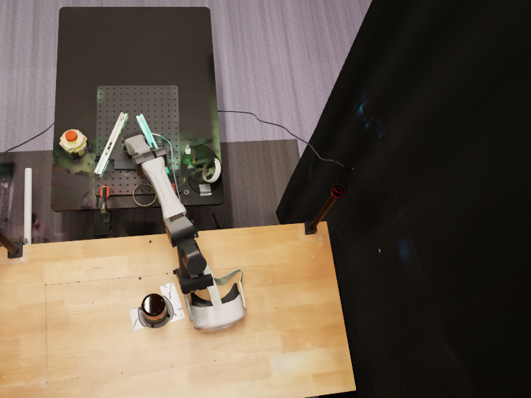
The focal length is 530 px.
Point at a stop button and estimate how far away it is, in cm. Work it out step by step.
Position in the image: (78, 149)
Opposite edges: (63, 133), (84, 154)
Span in pixels = √((84 - 63)² + (154 - 133)²) = 30 px
True span ≈ 10.4 cm
Depth = focal length · true span / span in pixels = 530 · 10.4 / 30 = 183.7 cm
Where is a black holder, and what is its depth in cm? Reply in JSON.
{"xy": [164, 318], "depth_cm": 172.5}
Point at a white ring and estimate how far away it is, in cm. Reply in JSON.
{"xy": [209, 177], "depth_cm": 189.8}
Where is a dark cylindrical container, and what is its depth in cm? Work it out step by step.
Position in the image: (153, 312)
Opposite edges: (154, 293), (154, 319)
Span in pixels = 319 - 293 = 26 px
True span ≈ 8.2 cm
Depth = focal length · true span / span in pixels = 530 · 8.2 / 26 = 167.2 cm
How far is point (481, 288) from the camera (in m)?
1.082
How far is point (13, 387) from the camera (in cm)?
161.4
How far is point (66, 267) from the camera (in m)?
1.770
